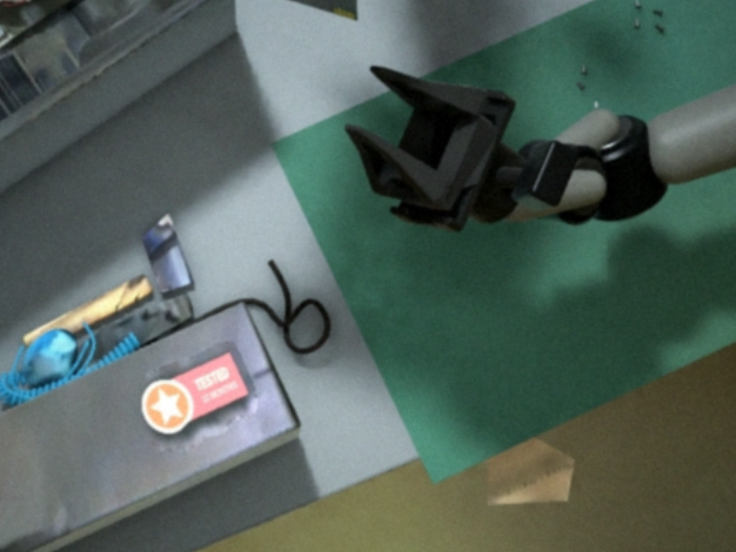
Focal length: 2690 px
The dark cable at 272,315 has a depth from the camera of 2.1 m.
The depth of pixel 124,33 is 2.1 m.
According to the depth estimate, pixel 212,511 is 2.1 m from the camera.
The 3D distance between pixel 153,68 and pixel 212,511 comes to 0.3 m.
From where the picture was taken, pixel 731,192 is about 2.1 m away.
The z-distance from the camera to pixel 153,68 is 2.0 m.
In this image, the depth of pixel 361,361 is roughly 2.1 m.
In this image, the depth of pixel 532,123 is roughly 2.1 m.
